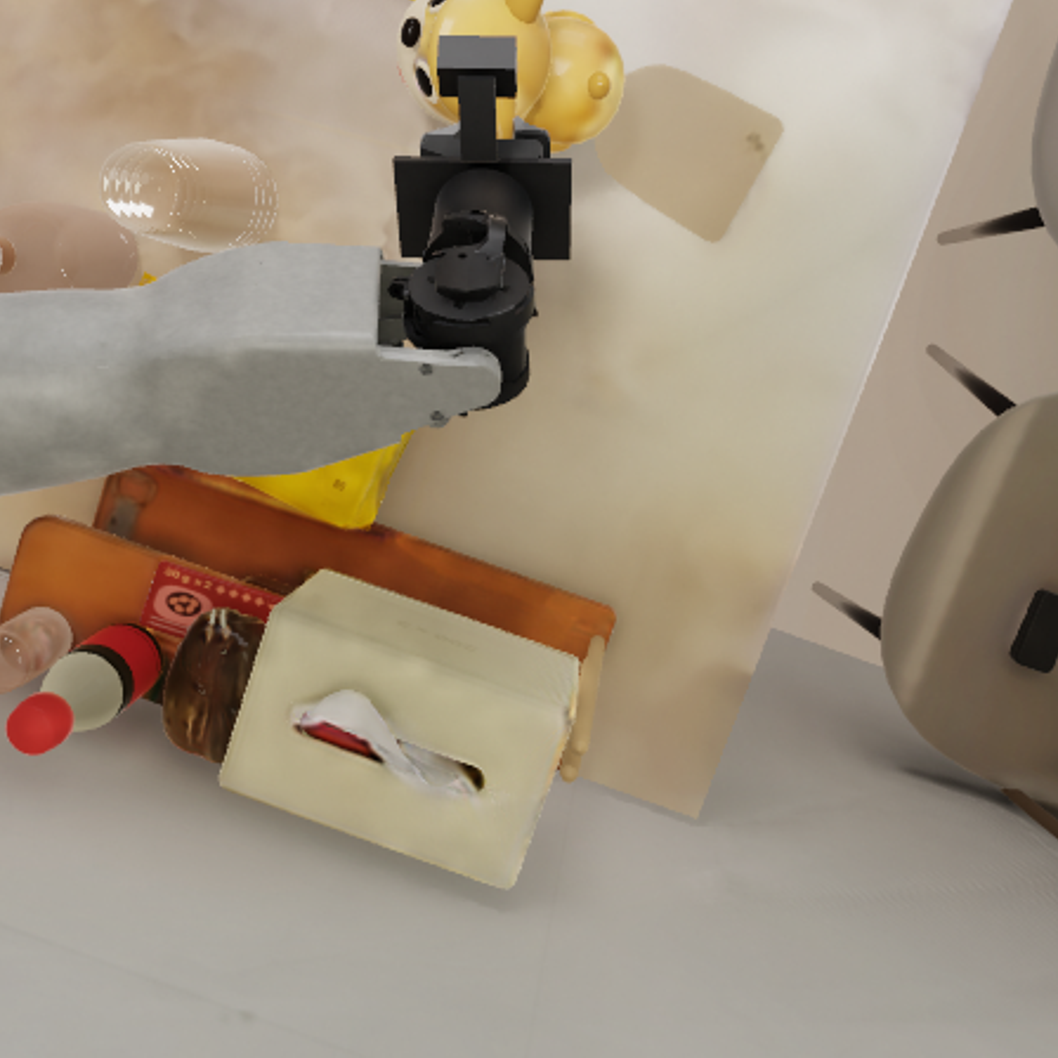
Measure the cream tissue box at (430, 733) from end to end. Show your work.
Real span ~ 19.2 cm
Edge pixels: (253, 670), (552, 777)
Apparent span = sqrt((552 - 253)**2 + (777 - 670)**2) = 318 px
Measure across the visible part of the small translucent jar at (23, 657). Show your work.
Real span ~ 4.0 cm
Edge pixels: (4, 623), (35, 677)
Apparent span = sqrt((35 - 4)**2 + (677 - 623)**2) = 62 px
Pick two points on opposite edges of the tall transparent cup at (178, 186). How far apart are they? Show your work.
Real span ~ 6.8 cm
Edge pixels: (178, 139), (178, 245)
Apparent span = 245 - 139 = 106 px
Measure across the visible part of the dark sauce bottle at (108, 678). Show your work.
Real span ~ 5.1 cm
Edge pixels: (80, 642), (129, 704)
Apparent span = sqrt((129 - 80)**2 + (704 - 642)**2) = 79 px
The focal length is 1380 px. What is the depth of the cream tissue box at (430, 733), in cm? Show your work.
Distance = focal length * real span / apparent span = 1380 * 19.2 / 318 = 83.3 cm
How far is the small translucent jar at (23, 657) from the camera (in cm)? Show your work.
Distance = focal length * real span / apparent span = 1380 * 4.0 / 62 = 89.0 cm
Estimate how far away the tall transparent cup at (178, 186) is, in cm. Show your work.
Distance = focal length * real span / apparent span = 1380 * 6.8 / 106 = 88.5 cm
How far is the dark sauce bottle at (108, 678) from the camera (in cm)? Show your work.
Distance = focal length * real span / apparent span = 1380 * 5.1 / 79 = 89.1 cm
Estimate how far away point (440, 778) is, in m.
0.828
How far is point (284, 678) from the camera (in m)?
0.833
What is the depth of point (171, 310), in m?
0.685
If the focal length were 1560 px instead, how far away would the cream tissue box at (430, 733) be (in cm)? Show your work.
Distance = focal length * real span / apparent span = 1560 * 19.2 / 318 = 94.2 cm
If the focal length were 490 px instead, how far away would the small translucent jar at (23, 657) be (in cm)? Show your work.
Distance = focal length * real span / apparent span = 490 * 4.0 / 62 = 31.6 cm
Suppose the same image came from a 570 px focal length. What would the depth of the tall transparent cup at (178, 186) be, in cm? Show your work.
Distance = focal length * real span / apparent span = 570 * 6.8 / 106 = 36.6 cm
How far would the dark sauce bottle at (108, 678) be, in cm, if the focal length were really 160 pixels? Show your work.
Distance = focal length * real span / apparent span = 160 * 5.1 / 79 = 10.3 cm
